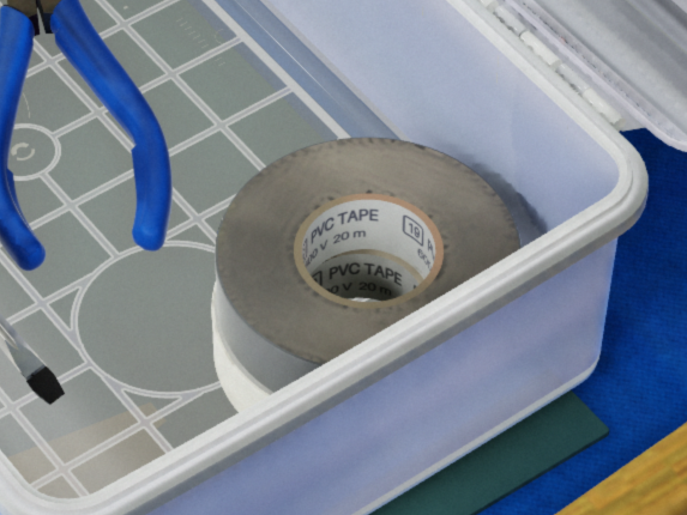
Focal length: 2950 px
Give me the depth of the point at (x=657, y=55). -> Depth: 75.6 centimetres.
Can you estimate how far the point at (x=146, y=212) is from the blue-handled pliers at (x=7, y=216)? -> I'd say 3.6 centimetres.
distance camera the blue-handled pliers at (x=7, y=216) -> It's roughly 76.1 centimetres from the lens.
